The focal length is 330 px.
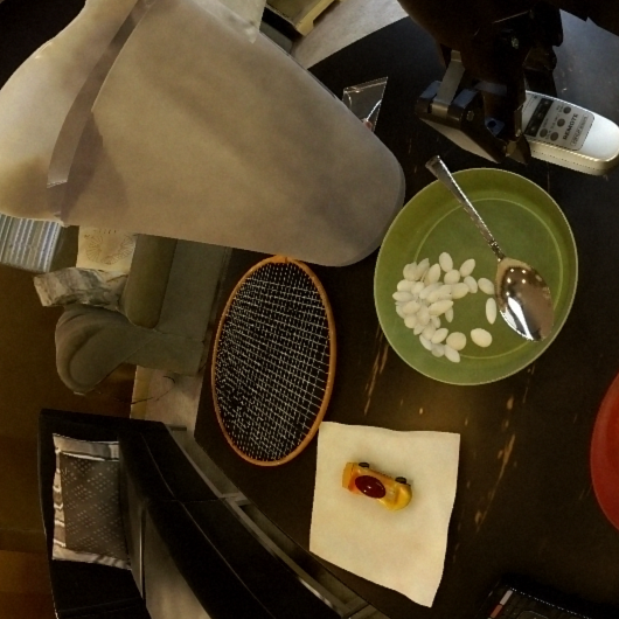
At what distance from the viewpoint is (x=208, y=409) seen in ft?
1.847

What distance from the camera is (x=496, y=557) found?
0.587 ft

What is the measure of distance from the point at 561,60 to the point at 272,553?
1133mm

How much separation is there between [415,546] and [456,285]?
23.4 cm

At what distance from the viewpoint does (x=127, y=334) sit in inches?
47.91

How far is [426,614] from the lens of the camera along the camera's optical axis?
19.8cm

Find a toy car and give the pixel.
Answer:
(388, 495)

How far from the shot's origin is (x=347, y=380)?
0.341 m

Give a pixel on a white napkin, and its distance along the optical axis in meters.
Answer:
(395, 562), 0.239 meters

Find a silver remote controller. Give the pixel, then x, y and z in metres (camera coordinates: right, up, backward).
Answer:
[568,141], at (0.156, 0.101, -0.138)

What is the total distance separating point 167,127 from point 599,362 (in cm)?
33.0

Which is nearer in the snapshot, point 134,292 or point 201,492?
point 201,492

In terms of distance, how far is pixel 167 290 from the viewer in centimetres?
132.6

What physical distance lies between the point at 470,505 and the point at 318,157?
0.306 meters

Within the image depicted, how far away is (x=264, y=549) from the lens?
745 millimetres

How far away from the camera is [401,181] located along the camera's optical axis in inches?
12.59

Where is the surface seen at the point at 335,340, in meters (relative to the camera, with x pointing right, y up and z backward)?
(0.028, -0.033, -0.354)

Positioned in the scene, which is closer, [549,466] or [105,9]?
[105,9]

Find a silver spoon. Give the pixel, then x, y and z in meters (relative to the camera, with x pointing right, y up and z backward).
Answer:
(535, 306), at (0.167, 0.002, -0.206)

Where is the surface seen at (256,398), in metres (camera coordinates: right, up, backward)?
(-0.076, -0.128, -0.457)

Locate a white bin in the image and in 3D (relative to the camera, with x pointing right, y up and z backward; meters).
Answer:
(242,131), at (-0.046, 0.123, -0.202)

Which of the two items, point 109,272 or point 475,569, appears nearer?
point 475,569
